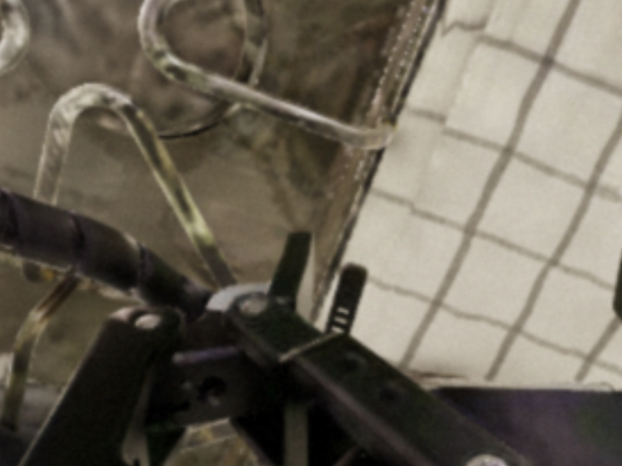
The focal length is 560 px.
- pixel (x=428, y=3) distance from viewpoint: 20.2 cm
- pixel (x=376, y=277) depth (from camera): 24.6 cm
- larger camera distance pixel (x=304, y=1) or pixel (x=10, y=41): pixel (x=304, y=1)
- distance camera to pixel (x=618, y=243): 22.4 cm
